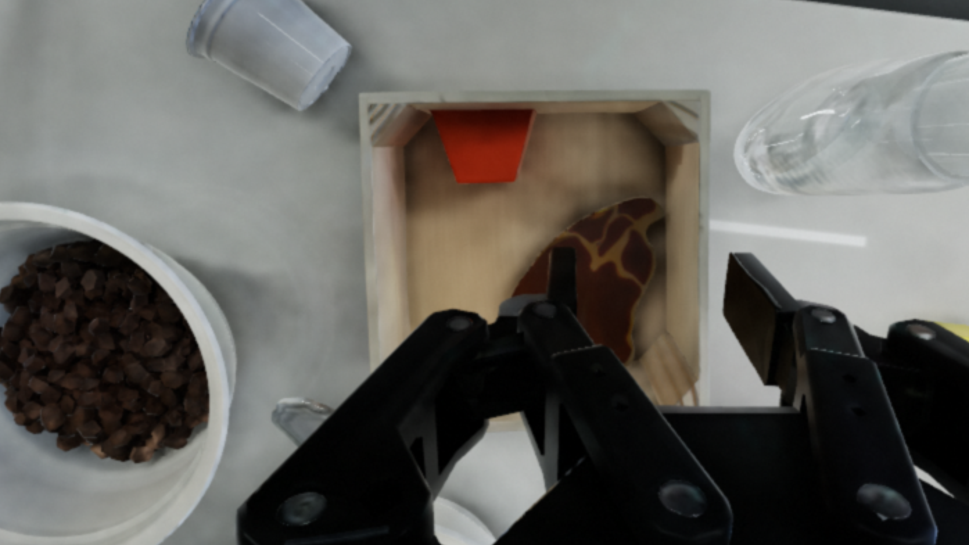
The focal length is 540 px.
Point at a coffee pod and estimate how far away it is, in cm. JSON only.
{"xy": [282, 52], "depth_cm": 21.6}
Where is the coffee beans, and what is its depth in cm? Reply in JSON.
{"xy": [28, 303], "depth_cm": 24.6}
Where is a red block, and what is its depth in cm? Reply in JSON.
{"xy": [502, 135], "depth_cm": 22.0}
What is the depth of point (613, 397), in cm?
8.5
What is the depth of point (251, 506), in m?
0.07
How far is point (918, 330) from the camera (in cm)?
11.5
